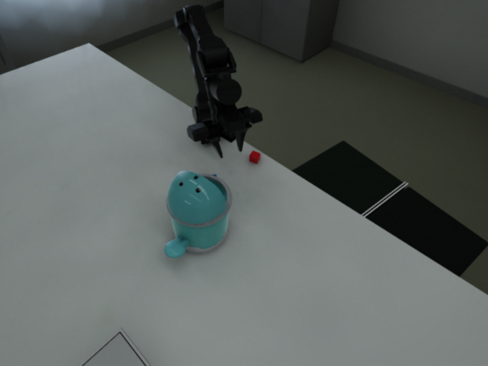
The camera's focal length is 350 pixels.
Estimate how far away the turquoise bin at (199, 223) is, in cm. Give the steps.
Actual size ≈ 12.9 cm
Edge pixels: (170, 214), (228, 216)
Size in pixels = sqrt((228 - 170)^2 + (216 - 214)^2) = 58 px
Depth = focal length * actual size / size in pixels = 350 * 12.9 / 58 = 77.8 cm
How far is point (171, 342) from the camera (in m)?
0.681
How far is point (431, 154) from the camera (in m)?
2.157
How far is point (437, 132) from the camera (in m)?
2.317
